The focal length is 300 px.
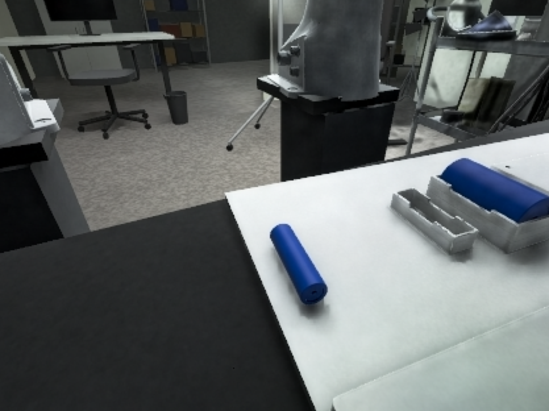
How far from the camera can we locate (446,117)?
55.29 inches

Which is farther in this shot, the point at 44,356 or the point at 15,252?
the point at 15,252

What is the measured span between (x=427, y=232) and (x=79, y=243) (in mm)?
227

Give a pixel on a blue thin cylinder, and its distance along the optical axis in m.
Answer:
[311,279], 0.145 m

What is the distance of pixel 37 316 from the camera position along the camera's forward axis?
0.507 feet

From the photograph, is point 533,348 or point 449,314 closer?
point 533,348

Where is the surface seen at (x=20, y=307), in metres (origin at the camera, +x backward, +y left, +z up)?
(-0.159, 0.132, -0.053)

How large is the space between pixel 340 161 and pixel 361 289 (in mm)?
364

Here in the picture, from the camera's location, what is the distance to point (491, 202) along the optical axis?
18.4 cm

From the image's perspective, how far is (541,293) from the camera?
15.5 cm

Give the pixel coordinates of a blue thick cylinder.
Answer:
(475, 178)

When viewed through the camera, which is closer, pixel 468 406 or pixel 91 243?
pixel 468 406

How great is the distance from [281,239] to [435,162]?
0.20 m

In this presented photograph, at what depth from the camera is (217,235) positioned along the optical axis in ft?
0.68

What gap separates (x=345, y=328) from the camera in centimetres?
13.9

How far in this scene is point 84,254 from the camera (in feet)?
0.63

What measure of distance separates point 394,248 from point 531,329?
73 mm

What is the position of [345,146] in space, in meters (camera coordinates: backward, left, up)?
(-0.486, -0.116, 0.096)

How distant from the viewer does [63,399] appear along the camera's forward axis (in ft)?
0.40
